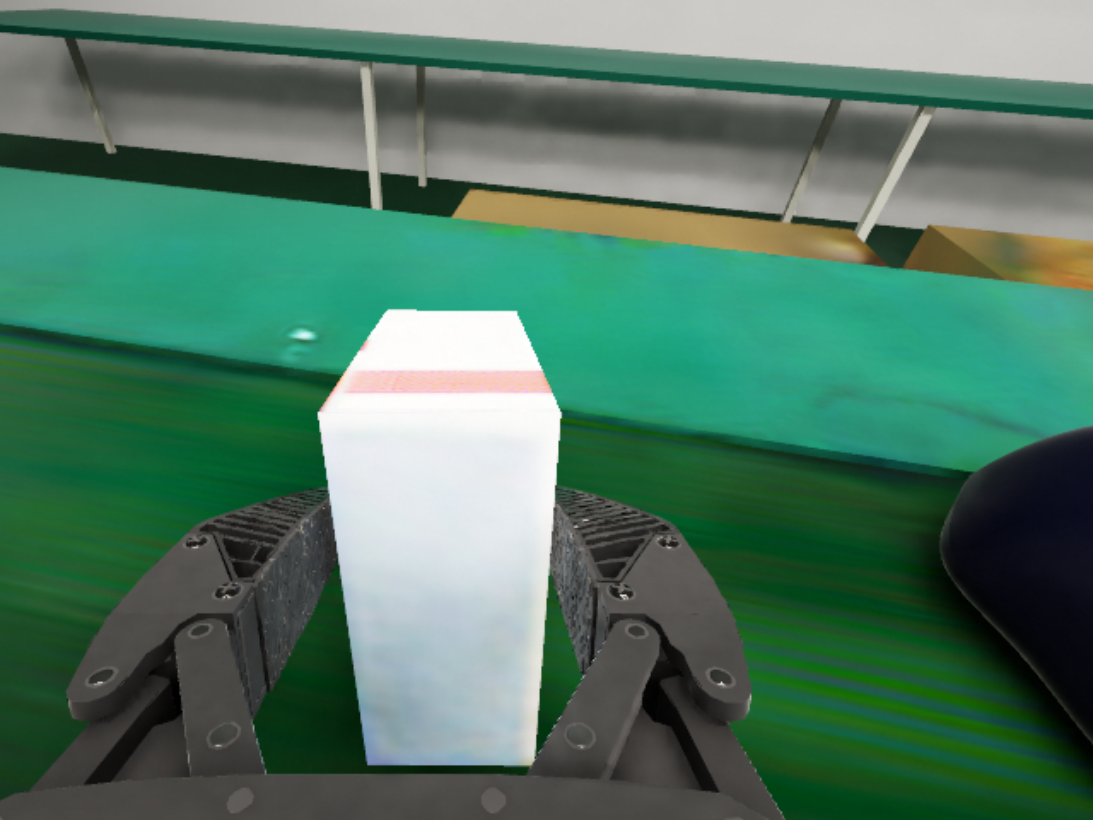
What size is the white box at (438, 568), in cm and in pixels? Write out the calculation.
Real size ≈ 17.1 cm
Opposite edges: (438, 310), (438, 764)
Size in the image = 764 - 310 = 454 px
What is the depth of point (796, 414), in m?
0.40
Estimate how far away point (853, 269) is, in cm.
62.6
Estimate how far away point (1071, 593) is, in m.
0.23
